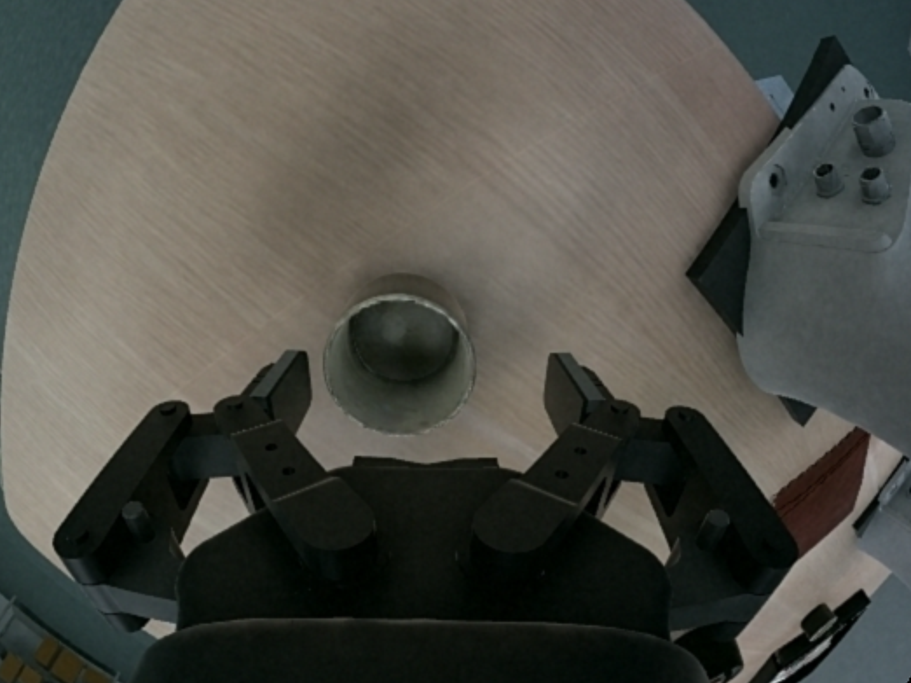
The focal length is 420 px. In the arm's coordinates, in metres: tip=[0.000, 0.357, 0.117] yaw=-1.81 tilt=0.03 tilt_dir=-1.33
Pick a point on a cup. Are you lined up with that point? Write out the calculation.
Cup: at (414, 336)
Where the gripper would land: (426, 335)
Gap right in the image ≈ -0.005 m
Gap up in the image ≈ 0.000 m
Image right, in the arm's axes = (cos(yaw), sin(yaw)) = (cos(-1.81), sin(-1.81)) = (-0.237, -0.972)
Image up, in the arm's axes = (-sin(yaw), cos(yaw)) = (0.972, -0.237)
Move = gap right * image right + gap up * image up = -0.005 * (-0.237, -0.972) + 0.000 * (0.972, -0.237) = (0.001, 0.005) m
Target = tip + move = (0.000, 0.357) + (0.001, 0.005) = (0.001, 0.362) m
Distance to move = sqrt(0.001^2 + 0.005^2) = 0.005 m
Lined up (within 0.02 m)? 0.005 < 0.02, so yes
